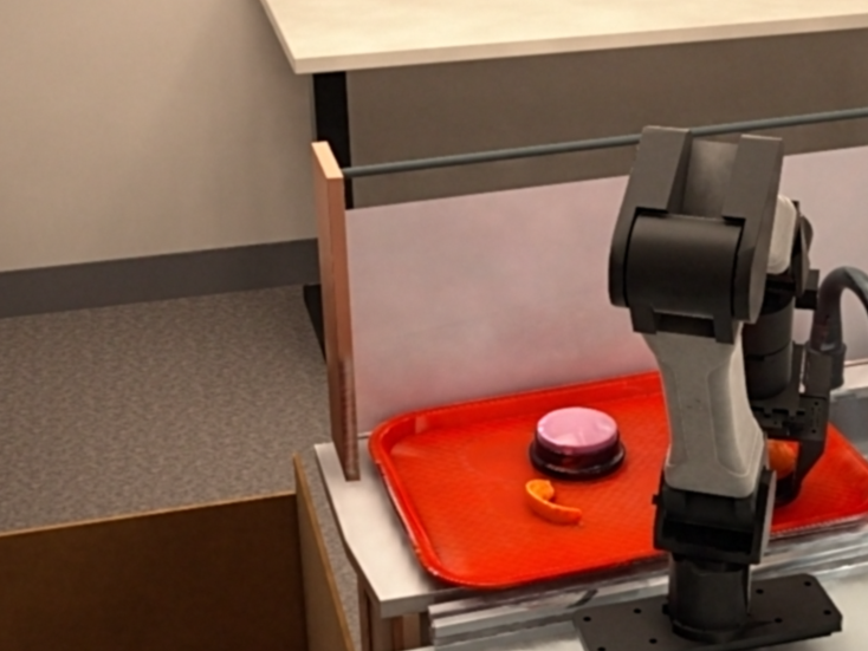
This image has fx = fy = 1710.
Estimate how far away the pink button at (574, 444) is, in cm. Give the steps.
True size ≈ 8.5 cm
Endpoints: (529, 444), (624, 444)
Apparent size = 624 - 529 = 95 px
Distance from the camera = focal length × true size / apparent size = 1710 × 8.5 / 95 = 153.0 cm
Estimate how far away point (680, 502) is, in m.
1.256
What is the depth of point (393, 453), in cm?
155.5
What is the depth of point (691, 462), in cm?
121.3
